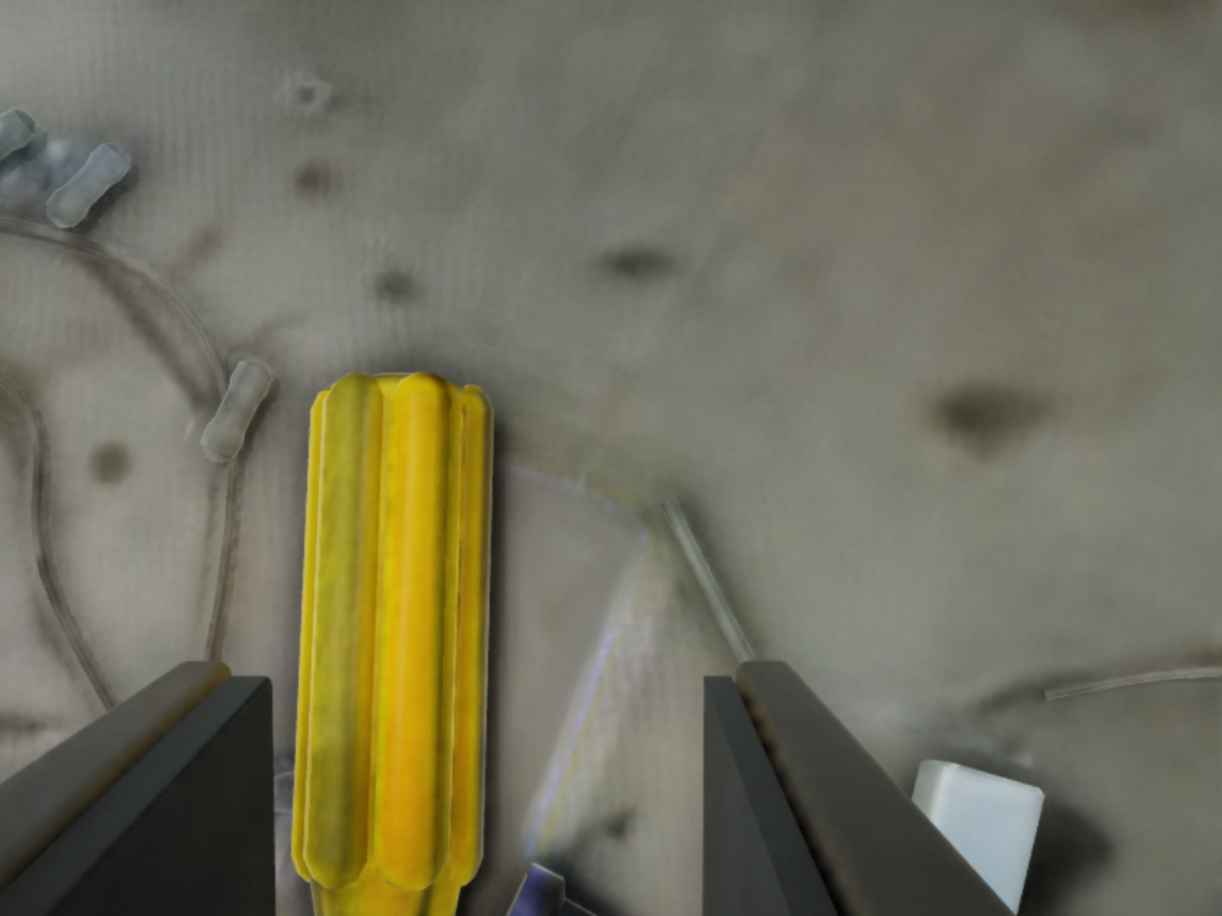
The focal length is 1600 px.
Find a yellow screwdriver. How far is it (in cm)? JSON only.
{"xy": [401, 810], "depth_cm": 14.7}
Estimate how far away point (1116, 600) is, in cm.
16.1
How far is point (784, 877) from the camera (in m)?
0.073
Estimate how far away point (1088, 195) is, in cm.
16.9
